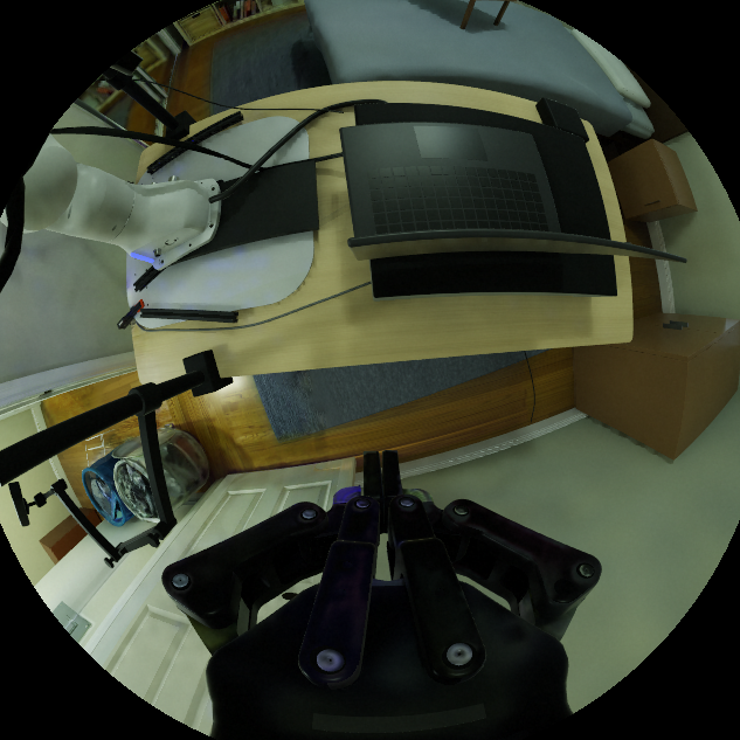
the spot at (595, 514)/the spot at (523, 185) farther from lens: the spot at (595, 514)
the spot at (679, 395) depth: 57.6 cm
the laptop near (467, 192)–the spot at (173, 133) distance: 66.7 cm
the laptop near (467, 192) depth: 32.8 cm
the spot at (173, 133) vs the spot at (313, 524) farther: the spot at (173, 133)
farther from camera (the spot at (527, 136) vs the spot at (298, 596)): the spot at (527, 136)
